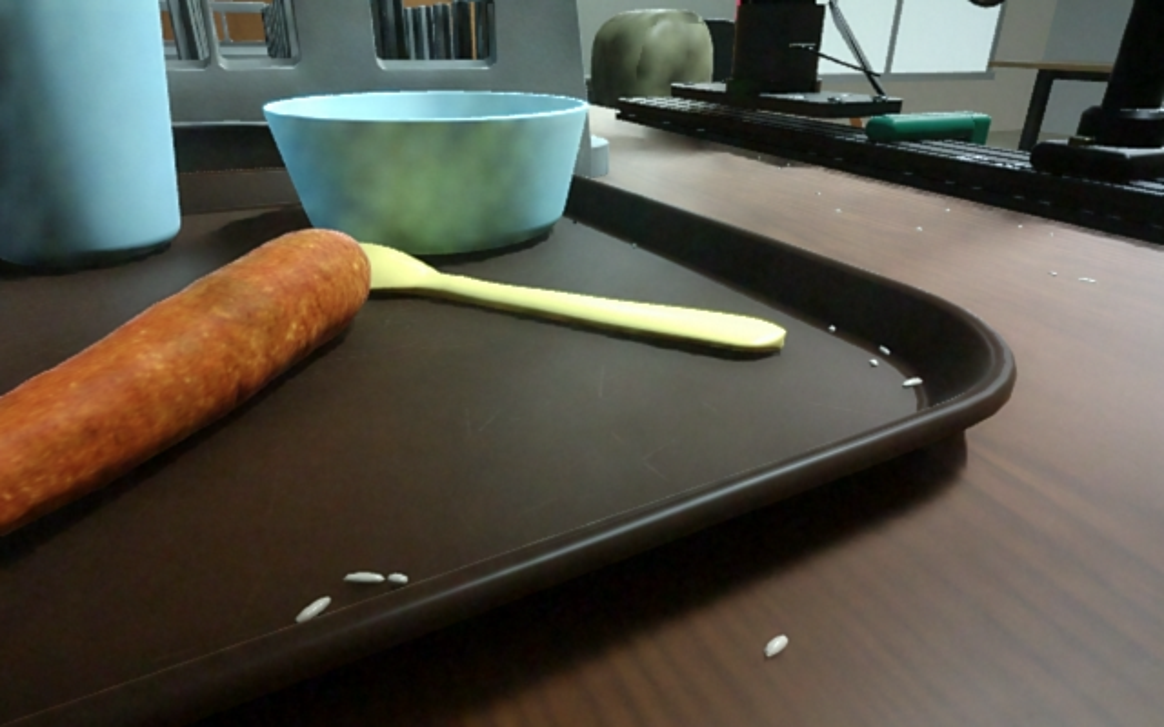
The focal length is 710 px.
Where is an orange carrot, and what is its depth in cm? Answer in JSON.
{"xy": [68, 442], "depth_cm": 10.7}
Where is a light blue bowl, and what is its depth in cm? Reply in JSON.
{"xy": [355, 160], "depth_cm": 22.6}
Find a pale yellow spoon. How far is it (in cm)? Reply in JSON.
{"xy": [406, 275], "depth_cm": 21.5}
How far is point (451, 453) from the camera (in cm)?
13.6
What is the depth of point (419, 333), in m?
0.190
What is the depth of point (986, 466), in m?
0.141
